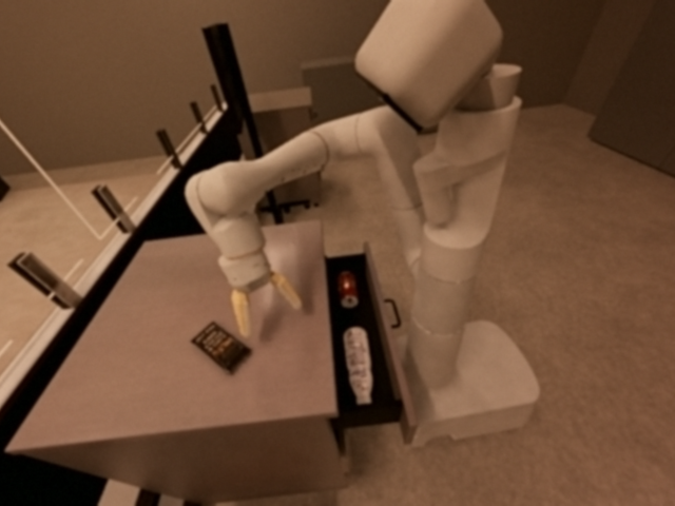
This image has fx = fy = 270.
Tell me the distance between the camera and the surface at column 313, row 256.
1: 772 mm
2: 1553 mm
1
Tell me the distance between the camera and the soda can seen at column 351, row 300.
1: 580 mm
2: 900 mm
2
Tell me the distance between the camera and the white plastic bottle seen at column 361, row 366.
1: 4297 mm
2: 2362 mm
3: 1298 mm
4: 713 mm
4
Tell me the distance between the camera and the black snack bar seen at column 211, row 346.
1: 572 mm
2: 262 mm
1
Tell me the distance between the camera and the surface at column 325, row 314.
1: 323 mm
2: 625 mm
2
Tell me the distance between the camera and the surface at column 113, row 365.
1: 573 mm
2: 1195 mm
1
